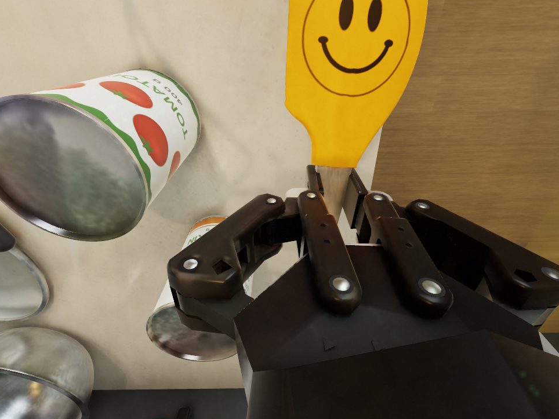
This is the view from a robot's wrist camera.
Relative to the spot at (271, 130), the spot at (510, 99) is further back by eight hundred thirty-three millimetres.
In this photo, of the spot at (51, 48) and the spot at (101, 210), the more distant one is the spot at (51, 48).
As far as I can tell, the spot at (496, 68) is one thousand two millimetres from the camera.
The spot at (458, 321) lies at roughly seventy-two millimetres from the camera.
The spot at (423, 372) lies at roughly forty millimetres from the camera.
